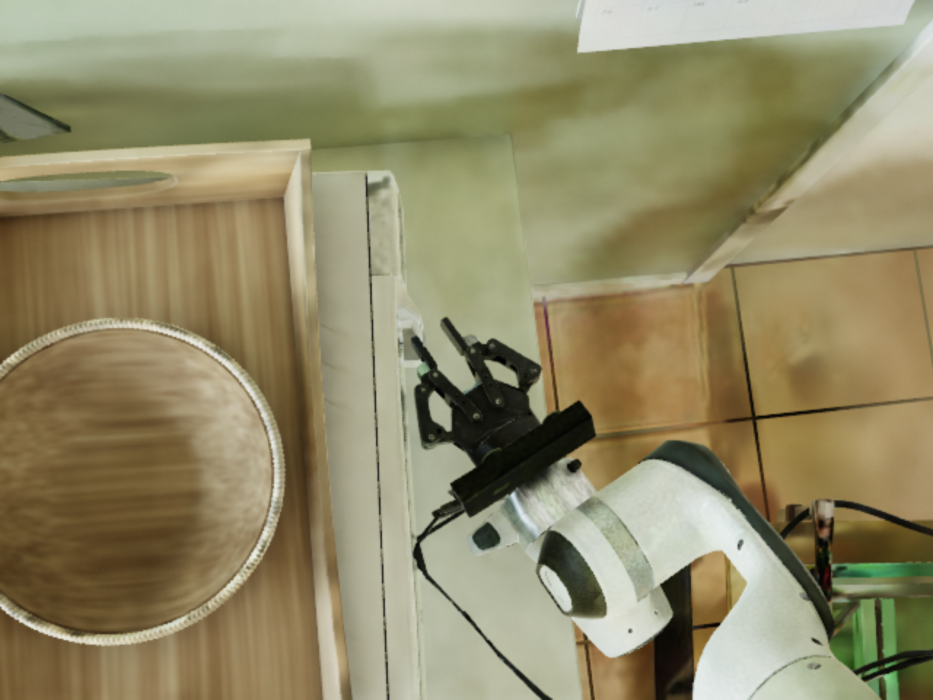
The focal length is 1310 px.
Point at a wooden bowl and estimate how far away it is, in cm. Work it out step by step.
Position in the image: (123, 515)
Endpoints: (142, 318), (142, 641)
Size in the image = 641 - 318 = 323 px
Physical size ≈ 24.6 cm
Depth = focal length * physical size / size in the image = 1310 * 24.6 / 323 = 99.8 cm
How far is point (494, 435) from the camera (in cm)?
121.4
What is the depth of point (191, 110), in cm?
127.0
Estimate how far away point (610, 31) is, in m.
1.14
